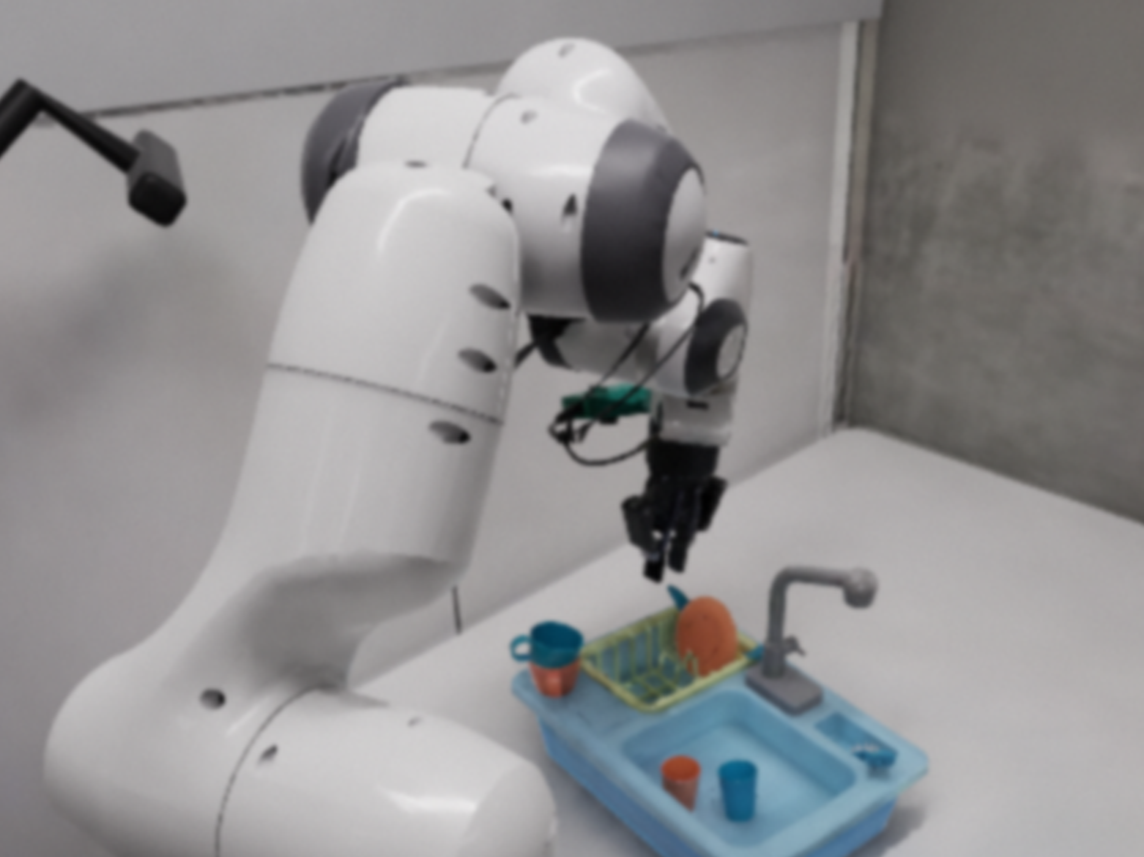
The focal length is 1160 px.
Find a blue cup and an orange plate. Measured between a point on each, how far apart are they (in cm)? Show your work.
Blue cup: at (562, 653), depth ≈ 120.4 cm
Orange plate: at (702, 631), depth ≈ 133.5 cm
Offset across the image ≈ 14.4 cm
Depth offset = 133.5 − 120.4 = 13.1 cm
Total distance = √(offset across the image² + depth offset²) = √(14.4² + 13.1²) = 19.5 cm
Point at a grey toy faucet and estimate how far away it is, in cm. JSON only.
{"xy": [795, 702], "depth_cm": 122.8}
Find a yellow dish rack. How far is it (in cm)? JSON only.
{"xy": [587, 666], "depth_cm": 128.0}
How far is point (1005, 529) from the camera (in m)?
1.80
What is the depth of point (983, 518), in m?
1.83
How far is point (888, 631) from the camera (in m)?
1.55
